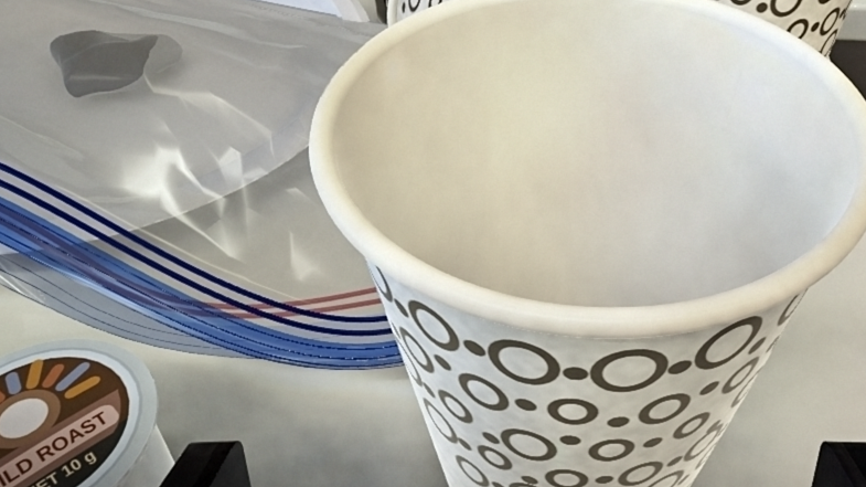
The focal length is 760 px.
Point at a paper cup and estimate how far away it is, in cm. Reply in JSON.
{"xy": [674, 216], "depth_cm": 17.2}
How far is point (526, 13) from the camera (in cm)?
14.9
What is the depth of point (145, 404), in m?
0.165
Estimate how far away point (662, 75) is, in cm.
15.4
